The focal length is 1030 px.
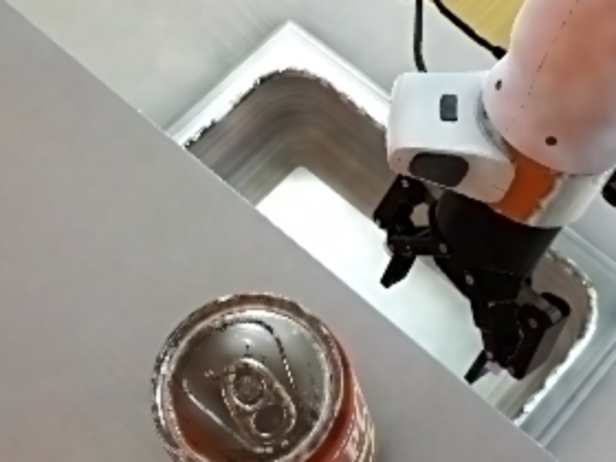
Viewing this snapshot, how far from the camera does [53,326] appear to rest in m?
0.416

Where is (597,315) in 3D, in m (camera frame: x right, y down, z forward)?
(0.263, 0.077, 0.916)

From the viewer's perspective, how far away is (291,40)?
3.524 feet

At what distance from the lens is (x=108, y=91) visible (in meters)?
0.455

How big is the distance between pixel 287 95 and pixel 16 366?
2.363 ft

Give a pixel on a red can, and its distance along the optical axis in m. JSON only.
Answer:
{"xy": [251, 368], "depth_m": 0.289}

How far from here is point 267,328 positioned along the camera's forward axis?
29.5cm

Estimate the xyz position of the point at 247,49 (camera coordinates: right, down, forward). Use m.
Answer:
(-0.062, -0.190, 1.077)

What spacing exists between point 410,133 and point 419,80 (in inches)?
1.72

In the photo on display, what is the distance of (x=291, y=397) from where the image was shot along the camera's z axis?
0.286 metres

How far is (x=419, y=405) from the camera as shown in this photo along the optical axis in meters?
0.383

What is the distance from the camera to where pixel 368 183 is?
1112mm

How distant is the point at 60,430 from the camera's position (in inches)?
15.73

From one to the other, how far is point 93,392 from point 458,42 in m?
0.741
